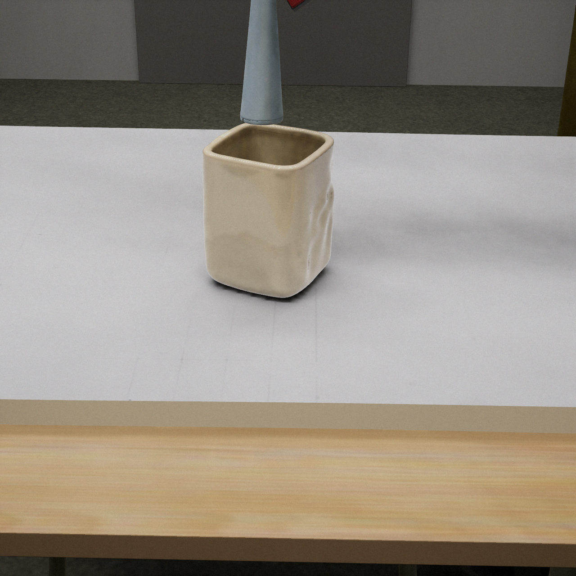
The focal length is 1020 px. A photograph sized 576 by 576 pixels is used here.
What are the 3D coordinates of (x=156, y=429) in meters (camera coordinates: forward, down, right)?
(0.647, 0.089, -0.083)

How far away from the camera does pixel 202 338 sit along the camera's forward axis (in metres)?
0.707

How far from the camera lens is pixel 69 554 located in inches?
22.42

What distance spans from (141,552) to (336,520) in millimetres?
110

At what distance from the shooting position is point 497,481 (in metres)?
0.605

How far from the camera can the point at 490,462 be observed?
620 millimetres

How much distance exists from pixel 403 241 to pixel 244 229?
170 millimetres

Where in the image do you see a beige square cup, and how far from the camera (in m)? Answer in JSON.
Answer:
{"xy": [262, 203], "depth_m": 0.715}

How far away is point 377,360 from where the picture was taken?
2.243ft

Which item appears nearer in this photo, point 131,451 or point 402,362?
point 131,451

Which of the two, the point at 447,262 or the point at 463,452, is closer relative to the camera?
the point at 463,452

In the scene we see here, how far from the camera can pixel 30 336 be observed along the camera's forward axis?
0.707m

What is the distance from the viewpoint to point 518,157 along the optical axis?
3.324 ft

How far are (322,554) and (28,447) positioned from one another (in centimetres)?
19.7

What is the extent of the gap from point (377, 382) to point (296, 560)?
139 mm

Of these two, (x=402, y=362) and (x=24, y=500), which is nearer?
(x=24, y=500)

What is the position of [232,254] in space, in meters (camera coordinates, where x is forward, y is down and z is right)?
(0.746, -0.025, -0.040)

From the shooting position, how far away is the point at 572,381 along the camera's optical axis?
0.663 metres

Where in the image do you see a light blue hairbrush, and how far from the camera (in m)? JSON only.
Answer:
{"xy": [263, 86], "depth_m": 0.700}
